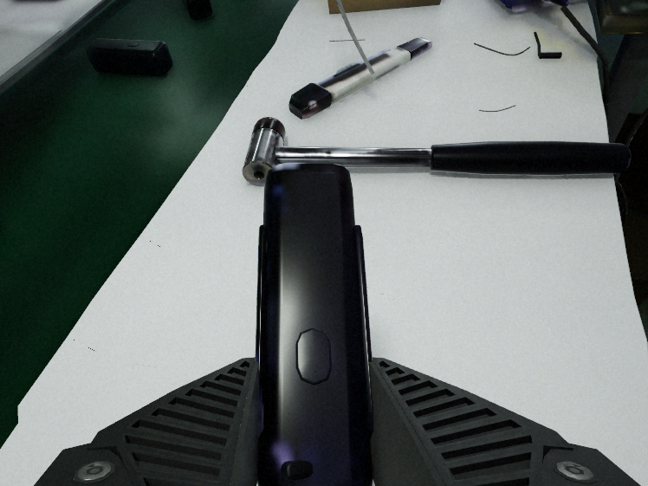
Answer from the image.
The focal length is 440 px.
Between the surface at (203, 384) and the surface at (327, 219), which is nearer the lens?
The surface at (203, 384).
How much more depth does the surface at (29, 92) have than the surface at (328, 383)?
Around 38.7 cm.
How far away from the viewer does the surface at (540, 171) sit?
Around 33.5 cm.
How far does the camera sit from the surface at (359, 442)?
Around 10.4 cm.
